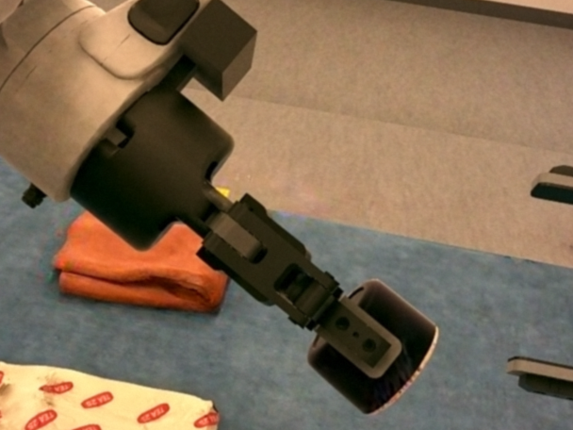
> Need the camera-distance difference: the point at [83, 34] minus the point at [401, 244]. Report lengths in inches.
-17.5 inches
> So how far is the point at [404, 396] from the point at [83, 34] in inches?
14.9 inches
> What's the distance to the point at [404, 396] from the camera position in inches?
24.9 inches
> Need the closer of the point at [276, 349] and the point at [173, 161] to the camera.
the point at [173, 161]
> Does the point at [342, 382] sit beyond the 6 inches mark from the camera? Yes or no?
yes
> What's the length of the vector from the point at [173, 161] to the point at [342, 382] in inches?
5.3 inches
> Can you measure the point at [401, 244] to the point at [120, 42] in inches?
19.4 inches
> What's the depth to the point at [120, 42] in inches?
15.1 inches
